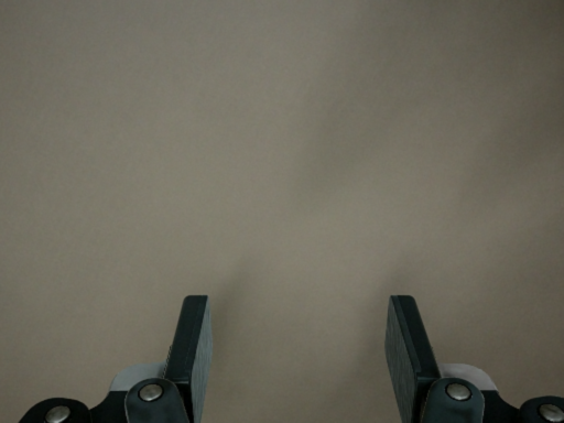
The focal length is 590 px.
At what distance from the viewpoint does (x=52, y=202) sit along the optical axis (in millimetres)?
211

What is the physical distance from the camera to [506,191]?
0.696 ft

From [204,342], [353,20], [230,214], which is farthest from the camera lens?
[230,214]

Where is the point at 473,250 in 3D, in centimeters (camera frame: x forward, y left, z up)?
(22.2, -7.3, -1.5)

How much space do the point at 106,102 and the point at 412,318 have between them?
0.395 feet

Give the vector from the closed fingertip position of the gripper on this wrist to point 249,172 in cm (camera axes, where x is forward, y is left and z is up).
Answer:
(2.9, 1.6, 4.5)

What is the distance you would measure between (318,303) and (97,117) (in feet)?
0.355

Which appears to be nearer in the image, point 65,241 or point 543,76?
point 543,76

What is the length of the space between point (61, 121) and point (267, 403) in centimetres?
14.3

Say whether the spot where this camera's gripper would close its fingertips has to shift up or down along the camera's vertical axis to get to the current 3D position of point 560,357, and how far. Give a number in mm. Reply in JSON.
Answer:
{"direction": "down", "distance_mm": 30}

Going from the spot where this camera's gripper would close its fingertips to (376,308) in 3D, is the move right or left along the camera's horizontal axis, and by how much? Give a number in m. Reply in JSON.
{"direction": "right", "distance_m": 0.033}

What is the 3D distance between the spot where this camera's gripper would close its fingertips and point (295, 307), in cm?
5.5

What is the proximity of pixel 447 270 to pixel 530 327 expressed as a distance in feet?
0.153

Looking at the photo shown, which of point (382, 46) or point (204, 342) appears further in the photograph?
point (382, 46)

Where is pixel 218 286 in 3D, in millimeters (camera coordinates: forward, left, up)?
(228, 25, -29)

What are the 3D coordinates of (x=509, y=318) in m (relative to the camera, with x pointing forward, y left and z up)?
(0.237, -0.092, -0.043)

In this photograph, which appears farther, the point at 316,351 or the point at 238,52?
the point at 316,351

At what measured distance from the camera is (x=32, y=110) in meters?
0.196

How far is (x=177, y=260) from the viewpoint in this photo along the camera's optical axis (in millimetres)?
222

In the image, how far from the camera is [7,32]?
0.185m

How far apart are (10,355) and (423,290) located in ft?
0.554

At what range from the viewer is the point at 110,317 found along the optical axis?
0.763 feet

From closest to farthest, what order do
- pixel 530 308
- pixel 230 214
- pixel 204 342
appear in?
pixel 204 342
pixel 230 214
pixel 530 308

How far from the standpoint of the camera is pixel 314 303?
0.760ft

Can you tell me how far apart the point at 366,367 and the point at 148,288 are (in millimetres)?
96

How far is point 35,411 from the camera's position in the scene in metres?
0.124

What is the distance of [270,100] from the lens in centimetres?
19.6
